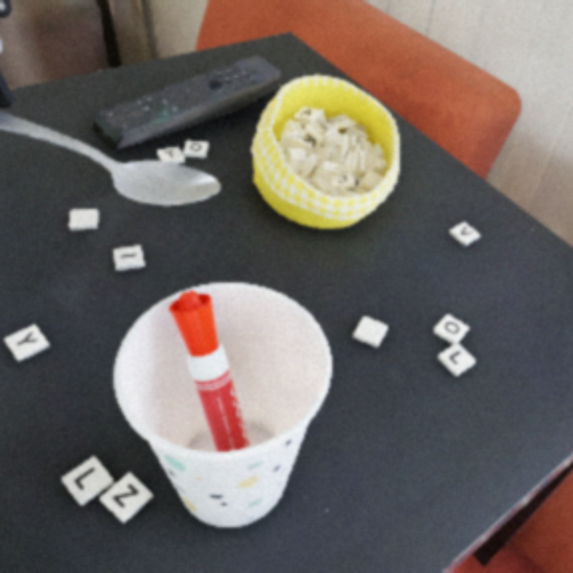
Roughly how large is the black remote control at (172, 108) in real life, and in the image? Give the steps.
Actual span ≈ 18.1 cm
Edges: (97, 135), (280, 70)
Span in pixels = √((280 − 97)² + (135 − 70)²) = 194 px
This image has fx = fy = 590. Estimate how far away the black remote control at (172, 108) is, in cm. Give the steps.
Distance from the camera = focal length × actual span / span in pixels = 590 × 18.1 / 194 = 55.0 cm
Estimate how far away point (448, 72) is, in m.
0.769
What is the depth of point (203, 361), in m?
0.263
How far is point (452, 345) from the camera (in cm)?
41.4
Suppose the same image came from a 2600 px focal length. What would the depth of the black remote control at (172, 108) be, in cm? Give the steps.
Distance from the camera = focal length × actual span / span in pixels = 2600 × 18.1 / 194 = 242.6 cm
